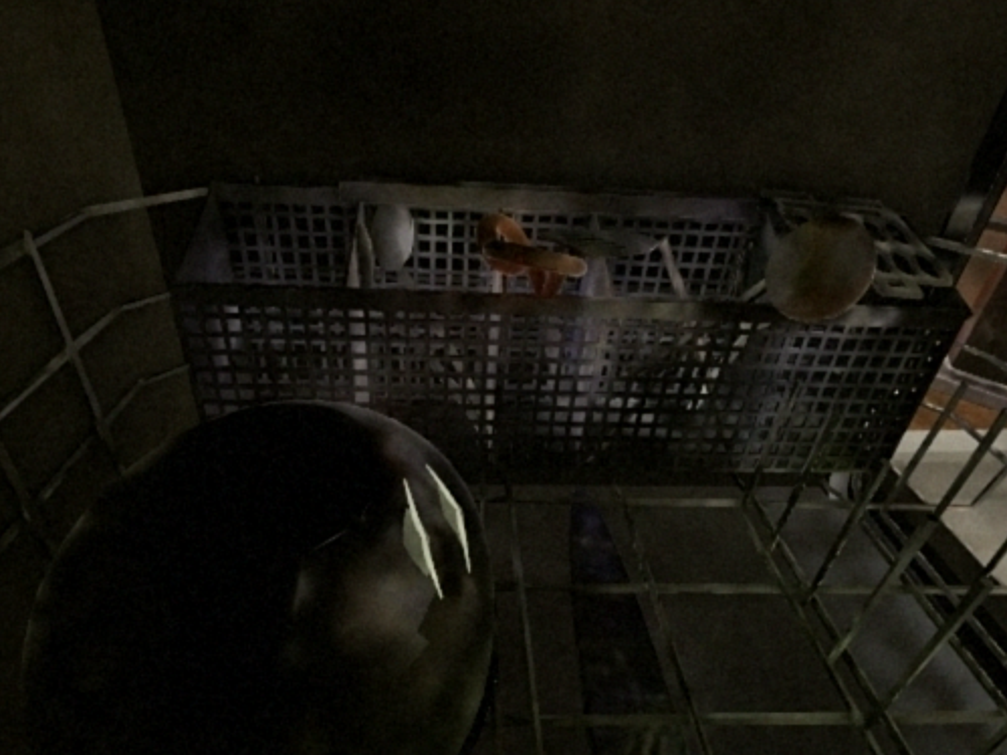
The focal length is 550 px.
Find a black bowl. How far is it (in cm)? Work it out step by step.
Position in the image: (325, 586)
Edges: (22, 648), (498, 648)
Size in the image = 498 - 22 = 476 px
True size ≈ 16.9 cm
Distance = focal length * true size / size in the image = 550 * 16.9 / 476 = 19.5 cm
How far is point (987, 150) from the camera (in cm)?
37.1
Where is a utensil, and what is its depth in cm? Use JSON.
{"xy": [600, 245], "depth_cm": 30.1}
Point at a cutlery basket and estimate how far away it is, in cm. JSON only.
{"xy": [664, 416], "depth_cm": 42.8}
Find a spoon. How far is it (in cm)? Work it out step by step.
Position in the image: (388, 231)
Edges: (389, 203), (396, 274)
Size in the image = sqrt((396 - 389)^2 + (274 - 203)^2) = 71 px
True size ≈ 4.4 cm
Distance = focal length * true size / size in the image = 550 * 4.4 / 71 = 34.1 cm
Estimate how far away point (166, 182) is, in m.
0.357
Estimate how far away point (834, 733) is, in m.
0.343
